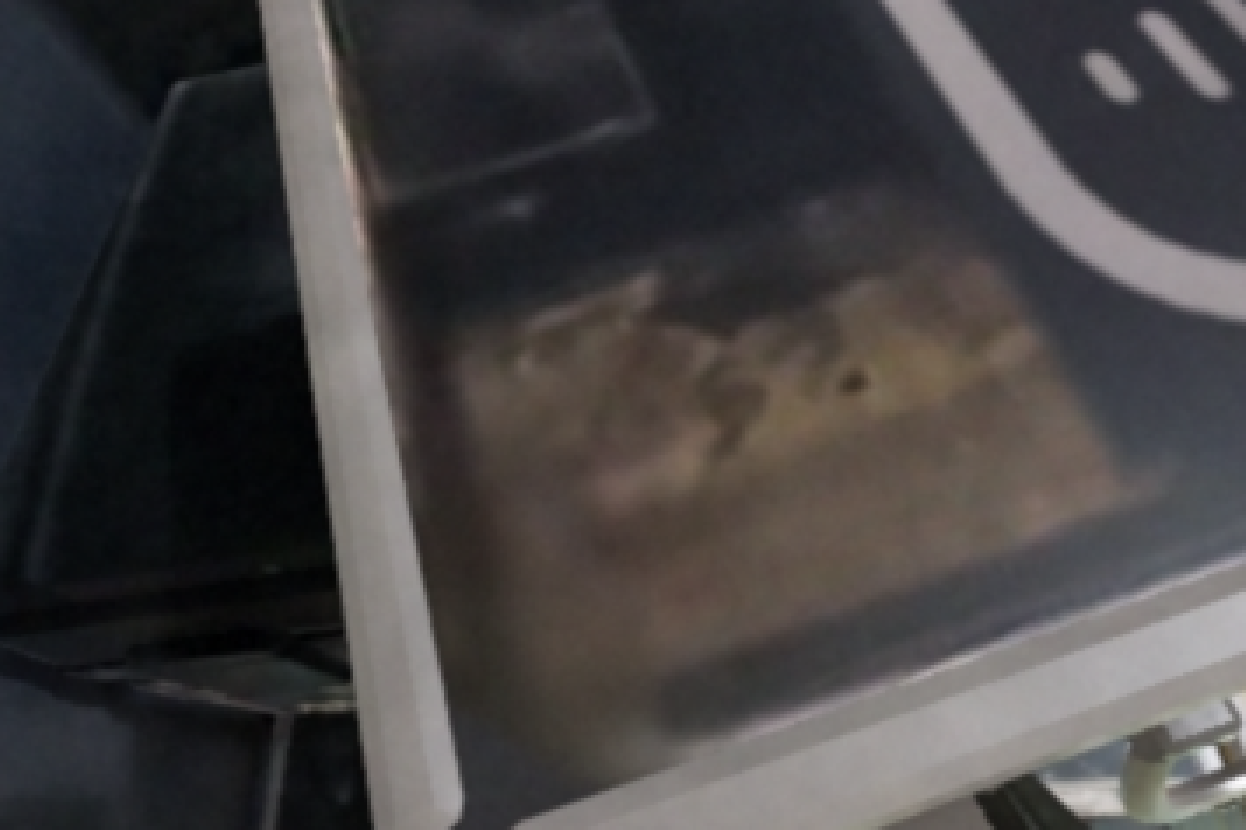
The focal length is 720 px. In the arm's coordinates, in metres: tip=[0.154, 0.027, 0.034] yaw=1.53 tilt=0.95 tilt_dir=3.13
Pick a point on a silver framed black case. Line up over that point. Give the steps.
Silver framed black case: pixel (988, 376)
Going straight down, the gripper lands at: (727, 795)
Error right in the picture ≈ 0.031 m
Error up in the picture ≈ 0.037 m
Picture right, in the arm's axes = (cos(yaw), sin(yaw)) = (cos(1.53), sin(1.53)) = (0.041, 0.999)
Picture up, in the arm's axes = (-sin(yaw), cos(yaw)) = (-0.999, 0.041)
Move = error right * picture right + error up * picture up = 0.031 * (0.041, 0.999) + 0.037 * (-0.999, 0.041) = (-0.036, 0.032) m
New position = tip + move = (0.154, 0.027) + (-0.036, 0.032) = (0.118, 0.059) m
Length of the move = sqrt((-0.036)^2 + 0.032^2) = 0.048 m
Lined up before the move (within 0.02 m)? 0.048 >= 0.02, so no
